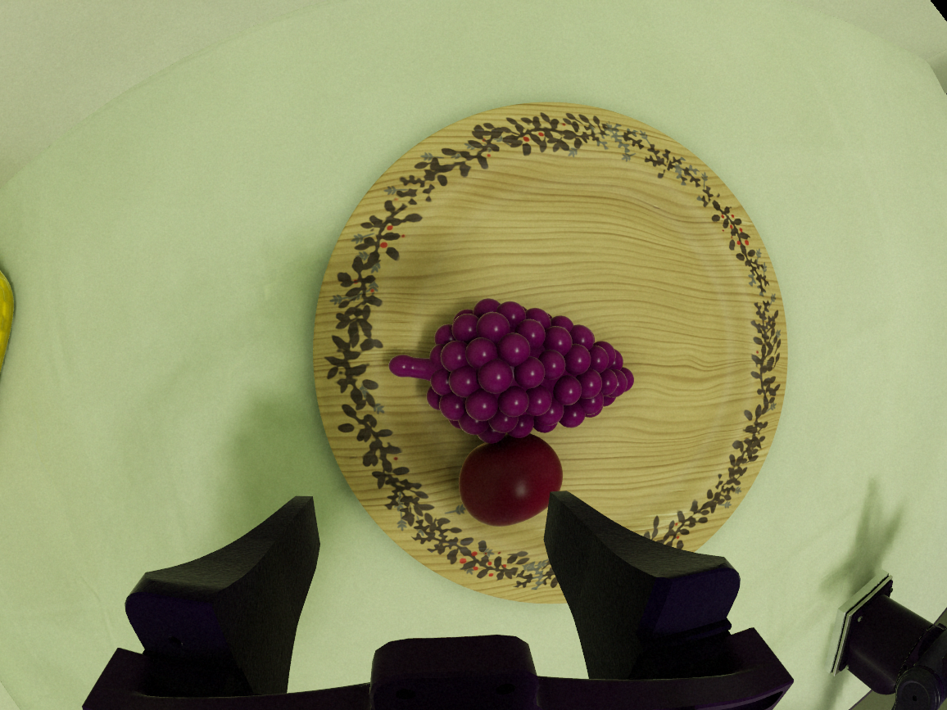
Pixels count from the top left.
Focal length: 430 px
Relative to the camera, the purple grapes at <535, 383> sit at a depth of 182 mm.
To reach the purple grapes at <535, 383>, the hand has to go right.
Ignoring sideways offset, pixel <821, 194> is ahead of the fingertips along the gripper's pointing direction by 136 mm.
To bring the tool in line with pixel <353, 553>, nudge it left.
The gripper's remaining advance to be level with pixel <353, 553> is 92 mm.
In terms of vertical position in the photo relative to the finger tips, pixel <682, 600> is further down.
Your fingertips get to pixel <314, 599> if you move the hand 76 mm to the left, 122 mm down and 86 mm forward.
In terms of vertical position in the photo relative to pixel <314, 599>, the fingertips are further up.
